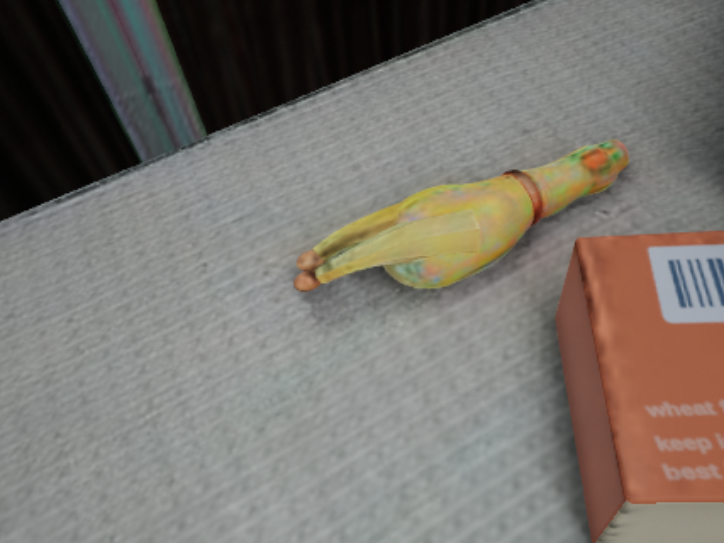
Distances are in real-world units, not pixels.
- the point at (295,272) distance from the point at (267,382): 50 millimetres
- the point at (375,270) distance from the yellow rubber chicken seen at (429,240): 35 millimetres
- the point at (250,190) distance from the point at (161,221): 41 millimetres
- the point at (304,216) distance from the point at (11,330): 127 millimetres
- range delta the point at (304,216) minus the point at (267,382): 45 millimetres
- the yellow rubber chicken seen at (429,240) depth from viewpoint: 234 millimetres
- measured depth of the point at (11,330): 261 millimetres
